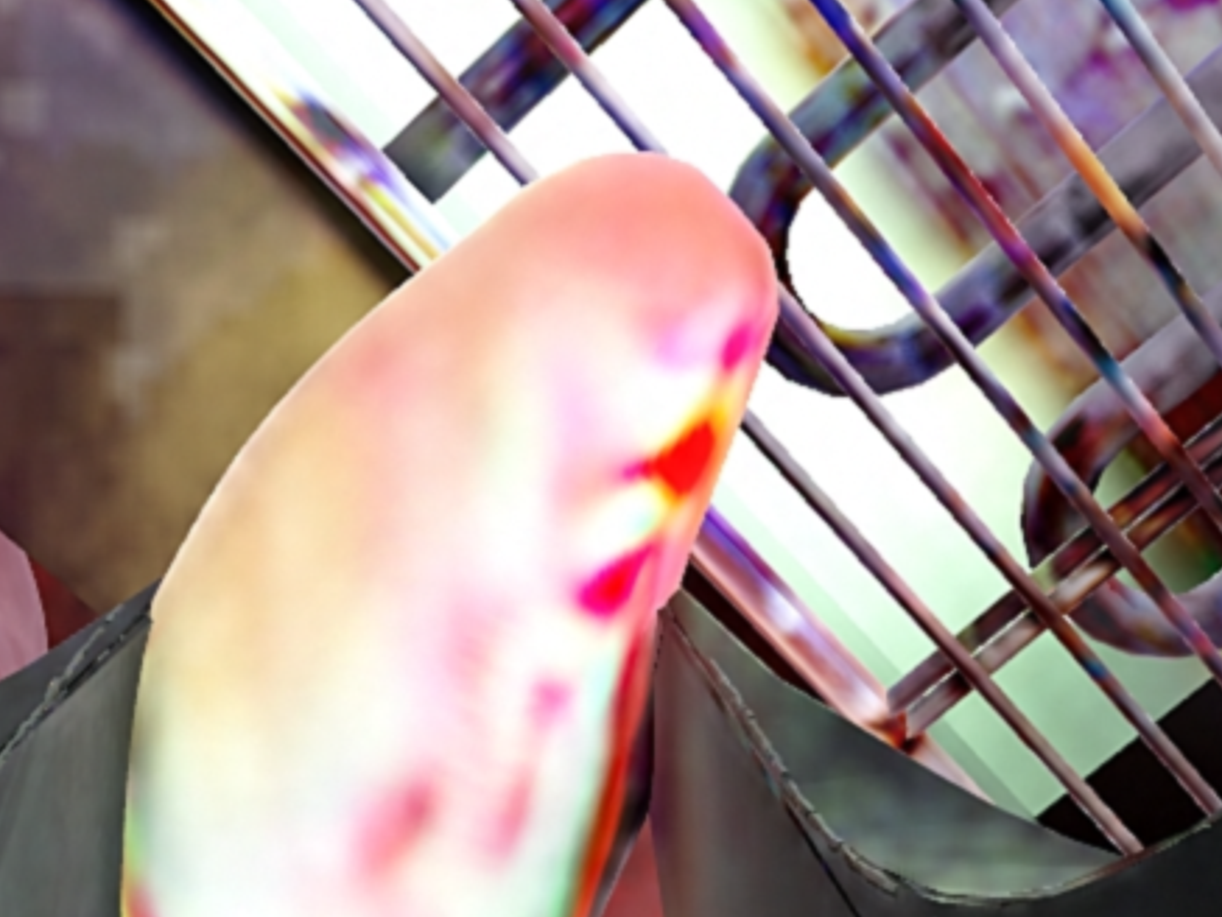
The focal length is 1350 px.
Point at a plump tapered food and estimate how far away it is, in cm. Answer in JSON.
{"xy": [356, 876], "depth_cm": 11.1}
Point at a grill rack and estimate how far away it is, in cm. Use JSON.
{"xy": [887, 711], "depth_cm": 23.5}
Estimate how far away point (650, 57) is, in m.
0.370
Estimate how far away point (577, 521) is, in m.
0.120
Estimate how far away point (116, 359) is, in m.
0.207
